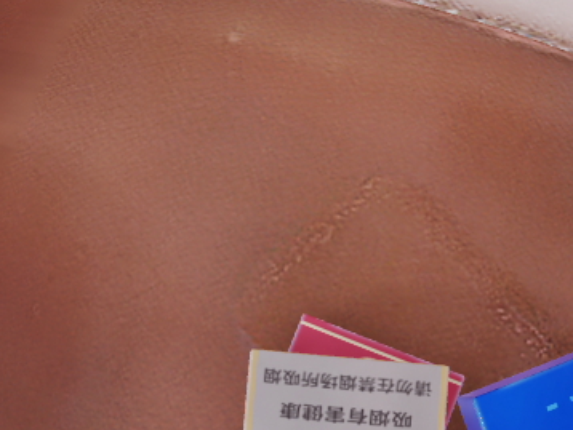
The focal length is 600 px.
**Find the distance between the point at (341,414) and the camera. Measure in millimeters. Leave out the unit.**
154

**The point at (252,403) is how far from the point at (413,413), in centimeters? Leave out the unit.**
4.4

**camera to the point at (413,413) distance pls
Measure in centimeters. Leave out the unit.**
15.3

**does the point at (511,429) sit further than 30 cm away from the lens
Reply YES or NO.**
NO

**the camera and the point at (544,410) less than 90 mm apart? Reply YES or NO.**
NO

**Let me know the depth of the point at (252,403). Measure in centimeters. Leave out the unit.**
15.7

